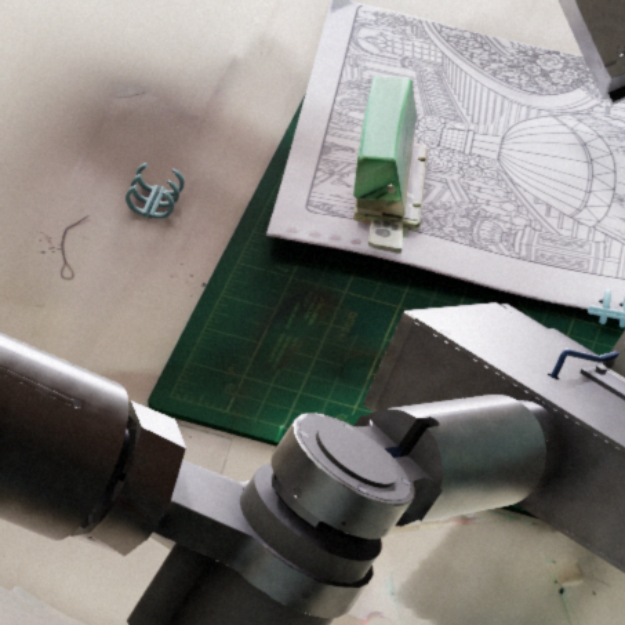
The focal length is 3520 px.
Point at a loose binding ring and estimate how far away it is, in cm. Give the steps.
Pixel: (175, 189)
Endpoints: (132, 181), (177, 201)
Size in pixels = sqrt((177 - 132)**2 + (201 - 181)**2) = 49 px
True size ~ 2.3 cm
Distance = focal length * true size / size in pixels = 3520 * 2.3 / 49 = 165.2 cm
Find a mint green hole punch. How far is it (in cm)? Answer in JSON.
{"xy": [385, 163], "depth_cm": 159.3}
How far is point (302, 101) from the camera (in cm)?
170.1
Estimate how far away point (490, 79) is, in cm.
173.9
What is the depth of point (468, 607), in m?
1.452
